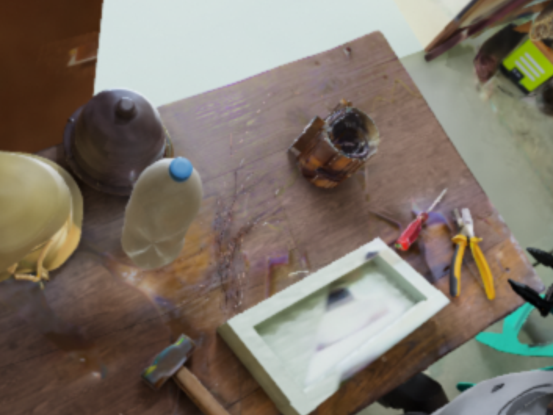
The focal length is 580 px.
What's the z-distance of the translucent white bottle @ x=159, y=204 from the camera? I need it in m. Just the number.
0.783
What's the z-distance of the pale shallow crate @ x=368, y=312 from the camera? I need it in m. Just the number.
1.092
What's the z-distance of the dark purplish-grey dome @ x=116, y=121 from the camera? I need it in m. Just the number.
0.935
What's the z-distance of point x=331, y=174 from the camera? I need it in m. Just the number.
1.130
What's the z-distance of the brown slatted cylinder @ x=331, y=154 from the camera? I need it in m. Just the number.
1.096
What's the z-distance of the sledge hammer @ x=174, y=353 from the camera? I need it in m. Just the number.
0.949
Checking: how far is the yellow safety helmet @ x=0, y=229 from my camera right now? I need it in m. Just the number.
0.822
